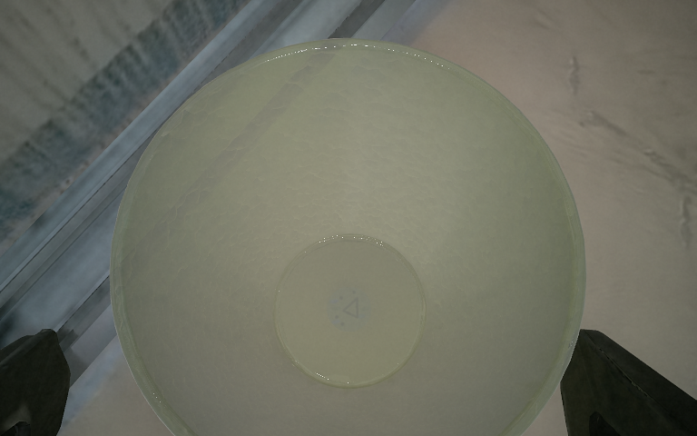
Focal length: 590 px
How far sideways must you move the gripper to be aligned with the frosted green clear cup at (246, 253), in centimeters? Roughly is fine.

Left: 2 centimetres

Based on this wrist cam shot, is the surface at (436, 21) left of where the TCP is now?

No

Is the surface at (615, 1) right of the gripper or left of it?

Right

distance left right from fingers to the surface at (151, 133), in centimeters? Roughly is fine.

Left: 8 centimetres

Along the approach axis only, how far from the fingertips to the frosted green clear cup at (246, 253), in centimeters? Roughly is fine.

5 centimetres

